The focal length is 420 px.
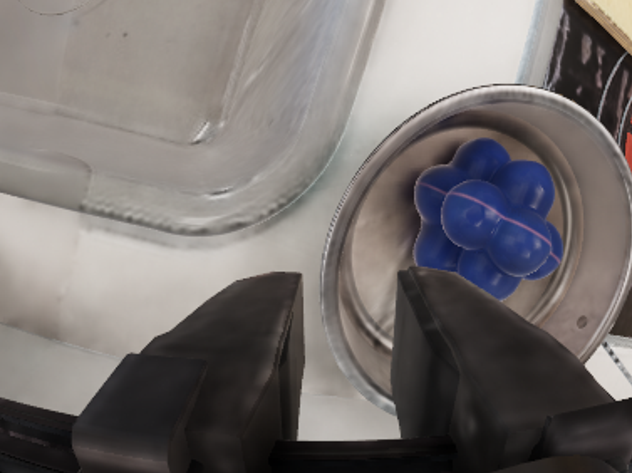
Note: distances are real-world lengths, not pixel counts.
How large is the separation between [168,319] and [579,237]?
0.456 feet

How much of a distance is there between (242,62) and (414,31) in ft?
0.26

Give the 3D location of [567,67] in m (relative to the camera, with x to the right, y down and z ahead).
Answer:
(0.084, -0.056, 0.114)

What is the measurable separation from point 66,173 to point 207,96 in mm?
80

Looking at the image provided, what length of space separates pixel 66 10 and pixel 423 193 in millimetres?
163

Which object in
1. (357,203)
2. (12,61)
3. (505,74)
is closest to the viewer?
(357,203)

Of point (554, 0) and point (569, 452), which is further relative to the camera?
point (554, 0)

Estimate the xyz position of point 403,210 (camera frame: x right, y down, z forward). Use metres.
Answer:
(0.026, -0.008, 0.120)

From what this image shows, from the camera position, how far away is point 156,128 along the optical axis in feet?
0.53

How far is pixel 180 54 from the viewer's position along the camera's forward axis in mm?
154

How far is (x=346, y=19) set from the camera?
0.321 feet

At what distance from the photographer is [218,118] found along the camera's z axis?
0.17 meters

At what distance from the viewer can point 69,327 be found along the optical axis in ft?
0.38

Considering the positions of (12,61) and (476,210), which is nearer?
(476,210)

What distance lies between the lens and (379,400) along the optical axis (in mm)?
105

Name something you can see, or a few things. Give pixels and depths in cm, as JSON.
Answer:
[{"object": "blue grapes", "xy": [488, 220], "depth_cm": 9.2}]

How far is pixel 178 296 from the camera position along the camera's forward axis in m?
0.12

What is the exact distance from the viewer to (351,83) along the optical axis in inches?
4.08
